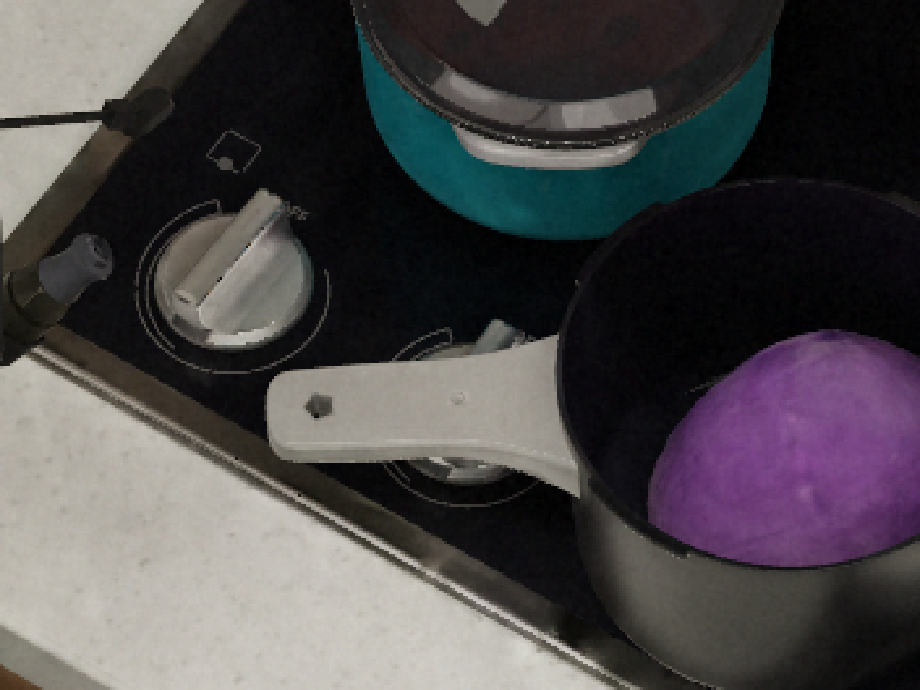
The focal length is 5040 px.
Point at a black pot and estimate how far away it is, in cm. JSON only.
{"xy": [680, 267], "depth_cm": 128.2}
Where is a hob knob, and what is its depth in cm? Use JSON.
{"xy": [239, 288], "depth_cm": 132.9}
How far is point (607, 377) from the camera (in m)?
1.291
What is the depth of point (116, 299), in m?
1.339
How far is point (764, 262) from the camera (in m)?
1.291
